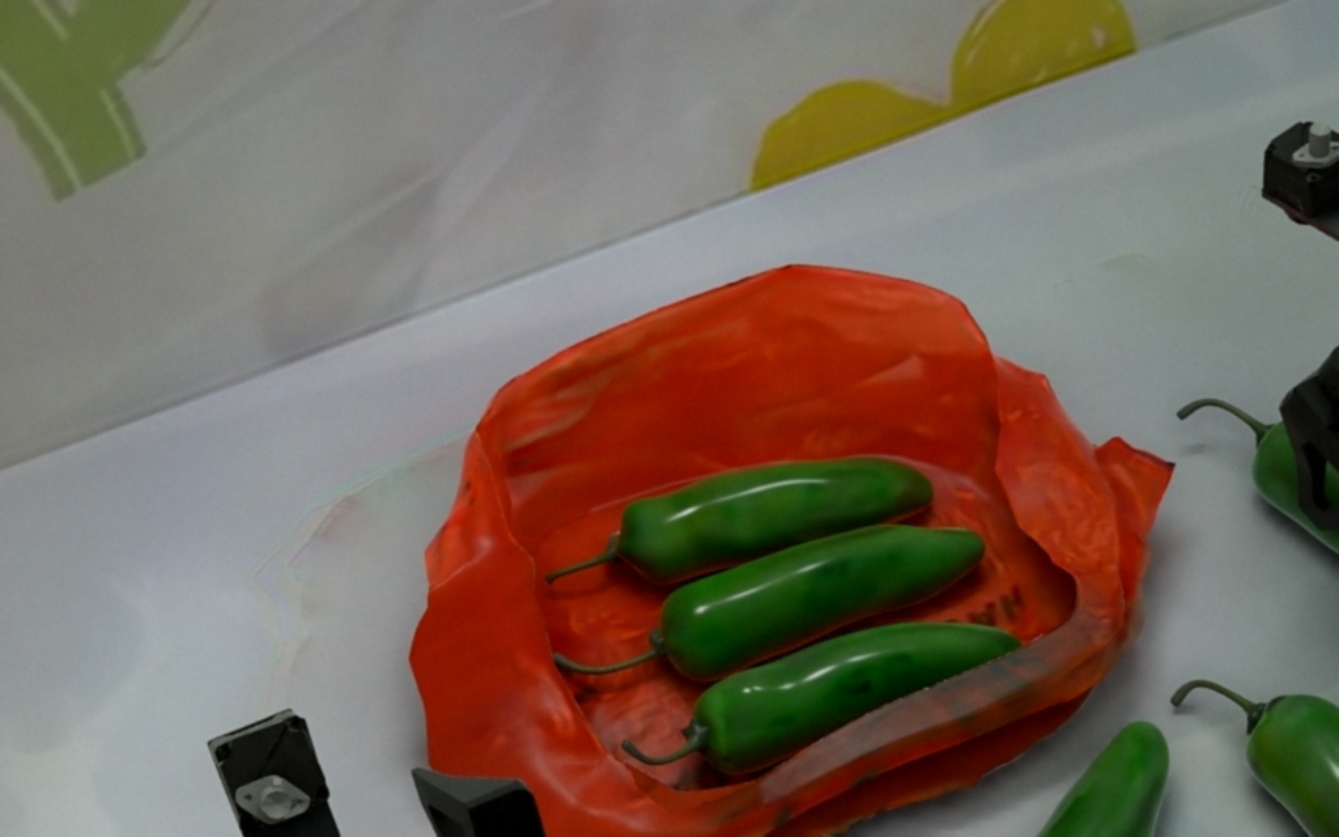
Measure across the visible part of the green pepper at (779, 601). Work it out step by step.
Real span ≈ 15.9 cm
Edges: (591, 674), (970, 529)
Apparent span = √((970 − 591)² + (674 − 529)²) = 406 px
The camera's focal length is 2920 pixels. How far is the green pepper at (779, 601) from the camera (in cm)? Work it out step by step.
Depth = focal length × real span ÷ apparent span = 2920 × 15.9 ÷ 406 = 114.4 cm
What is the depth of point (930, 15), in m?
1.313
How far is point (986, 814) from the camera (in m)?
1.089
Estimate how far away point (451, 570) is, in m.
1.108
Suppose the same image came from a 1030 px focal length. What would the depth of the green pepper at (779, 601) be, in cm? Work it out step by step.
Depth = focal length × real span ÷ apparent span = 1030 × 15.9 ÷ 406 = 40.3 cm
